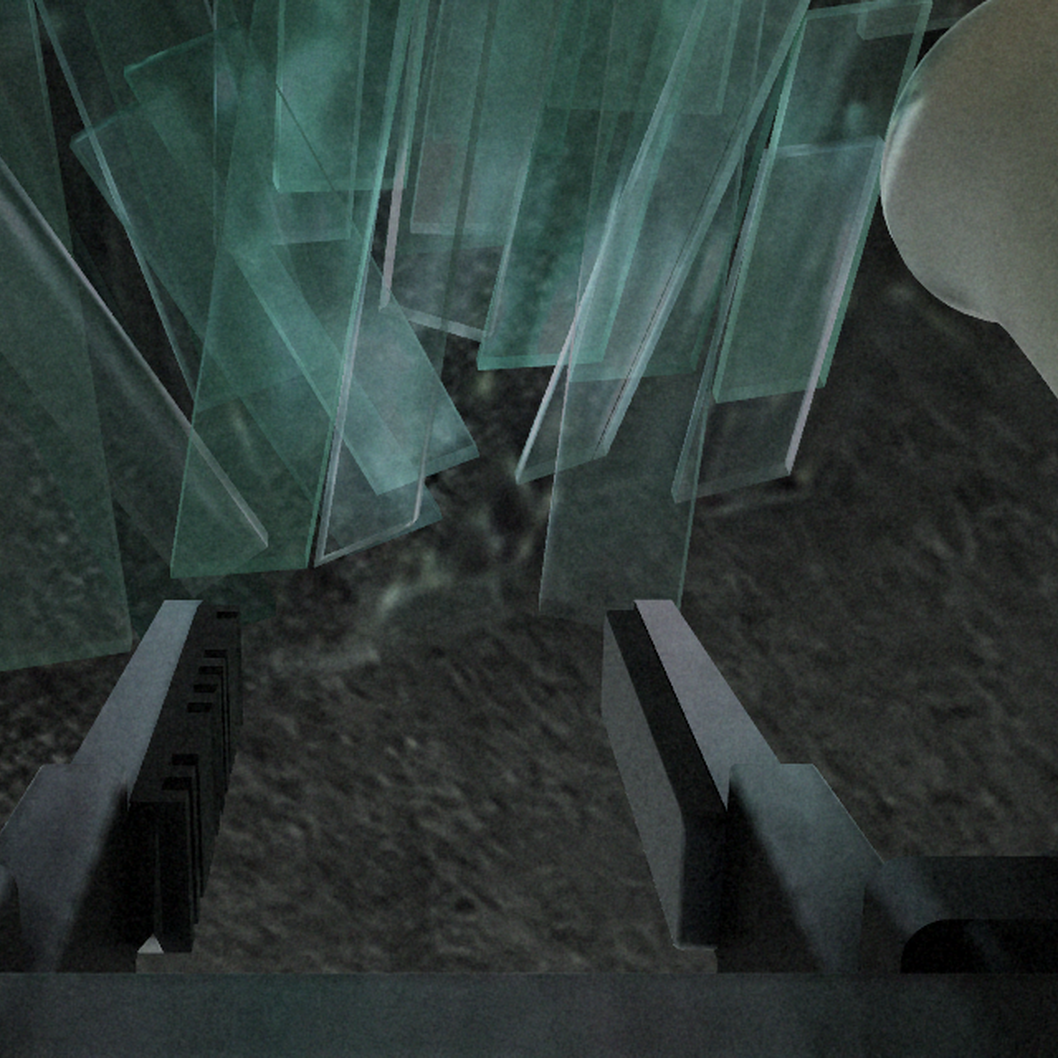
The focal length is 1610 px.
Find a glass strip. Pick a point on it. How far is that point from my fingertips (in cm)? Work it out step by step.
Where the fingertips would meet: at (418, 660), depth ≈ 15.6 cm
Glass strip: at (681, 121), depth ≈ 24.7 cm
Forward = object depth − fingertip depth = 24.7 − 15.6 = 9.1 cm
Right of the fingertips ≈ 4.2 cm
Down from the fingertips ≈ -7.5 cm
Straight-line distance = √(forward² + right² + down²) = √(9.1² + 4.2² + (-7.5)²) = 12.5 cm
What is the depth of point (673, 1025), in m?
0.06
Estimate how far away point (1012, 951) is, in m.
0.07
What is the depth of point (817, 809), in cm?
10.4
